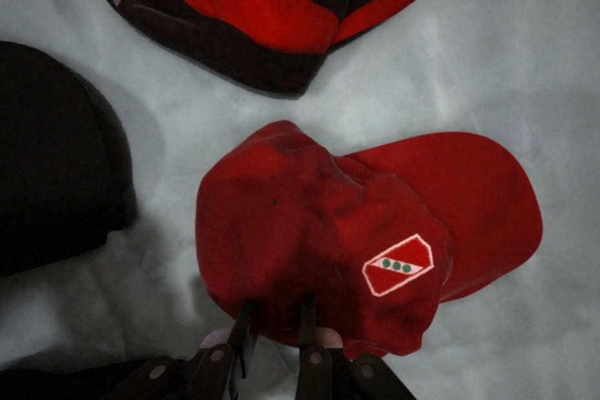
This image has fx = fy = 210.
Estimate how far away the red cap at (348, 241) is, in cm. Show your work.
Actual size ≈ 25.3 cm
Opposite edges: (194, 231), (533, 254)
Apparent size = √((533 − 194)² + (254 − 231)²) = 340 px
Depth = focal length × actual size ÷ apparent size = 210 × 25.3 ÷ 340 = 15.6 cm
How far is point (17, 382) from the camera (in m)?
0.169
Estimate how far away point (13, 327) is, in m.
0.194
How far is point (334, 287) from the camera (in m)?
0.124
